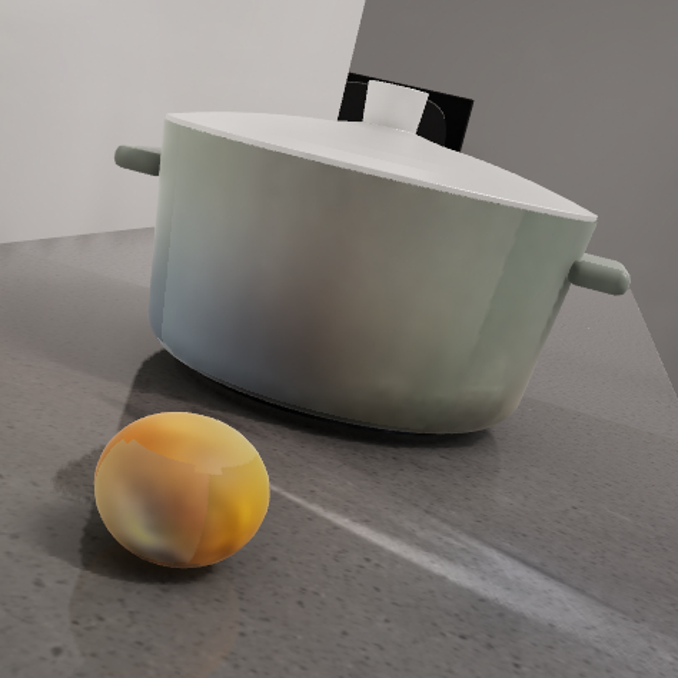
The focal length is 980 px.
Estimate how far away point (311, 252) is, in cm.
47.8
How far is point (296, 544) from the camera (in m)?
0.371
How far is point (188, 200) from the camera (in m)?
0.518
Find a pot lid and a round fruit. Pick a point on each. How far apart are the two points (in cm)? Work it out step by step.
Pot lid: pixel (339, 146), depth ~ 48.4 cm
Round fruit: pixel (212, 491), depth ~ 31.0 cm
Offset in the image plane ~ 15.2 cm
Depth offset = 48.4 - 31.0 = 17.4 cm
Total distance = sqrt(offset in the image plane**2 + depth offset**2) = sqrt(15.2**2 + 17.4**2) = 23.1 cm
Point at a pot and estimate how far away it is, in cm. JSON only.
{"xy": [424, 269], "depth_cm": 47.6}
